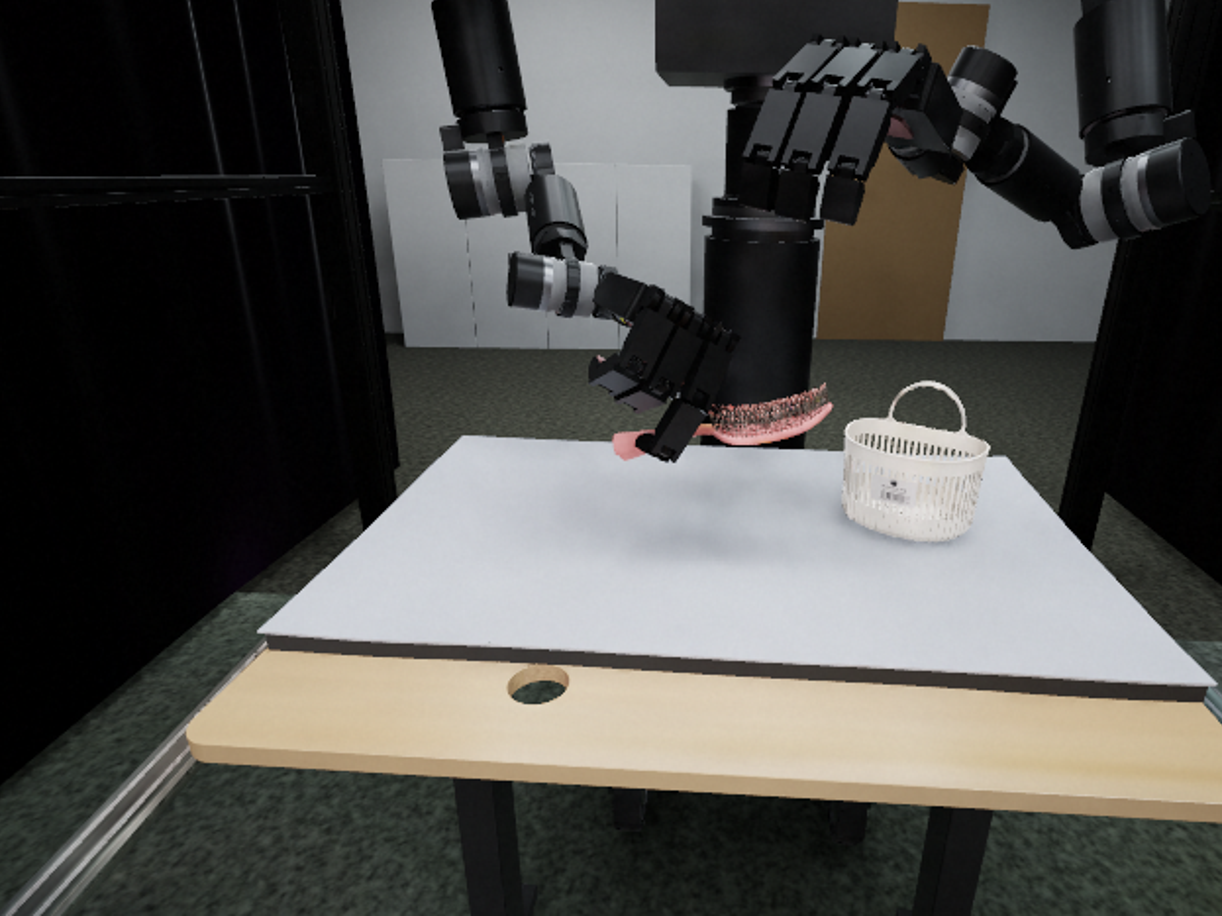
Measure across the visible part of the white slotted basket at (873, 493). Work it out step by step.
Physical span ~ 15.2 cm
Edge pixels: (843, 455), (984, 466)
Apparent span = sqrt((984 - 843)**2 + (466 - 455)**2) = 141 px
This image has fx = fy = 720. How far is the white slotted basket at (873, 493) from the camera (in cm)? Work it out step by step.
Depth = focal length * physical span / apparent span = 720 * 15.2 / 141 = 77.6 cm
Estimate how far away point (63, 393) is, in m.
1.335
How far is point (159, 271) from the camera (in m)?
1.543
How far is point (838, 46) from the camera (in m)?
0.577
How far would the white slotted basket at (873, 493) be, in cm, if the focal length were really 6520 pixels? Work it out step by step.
Depth = focal length * physical span / apparent span = 6520 * 15.2 / 141 = 702.9 cm
